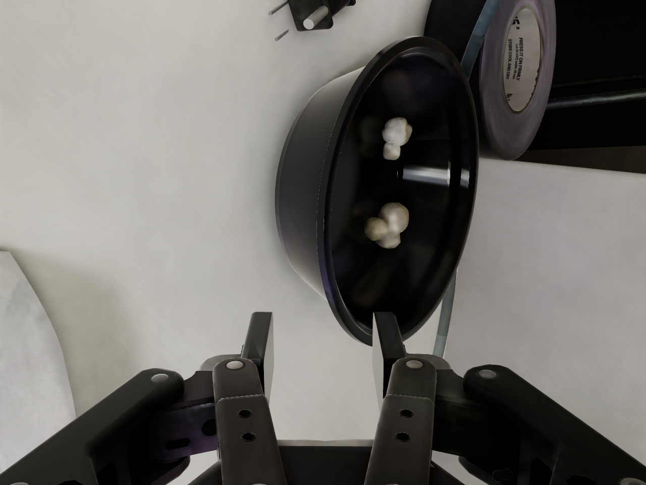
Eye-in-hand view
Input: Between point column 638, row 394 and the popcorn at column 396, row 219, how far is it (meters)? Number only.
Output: 0.795
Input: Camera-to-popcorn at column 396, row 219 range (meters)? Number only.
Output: 0.435
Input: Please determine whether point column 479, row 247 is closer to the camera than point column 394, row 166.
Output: Nope
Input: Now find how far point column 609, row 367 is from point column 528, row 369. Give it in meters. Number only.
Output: 0.136
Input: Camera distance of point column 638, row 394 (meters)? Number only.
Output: 1.033
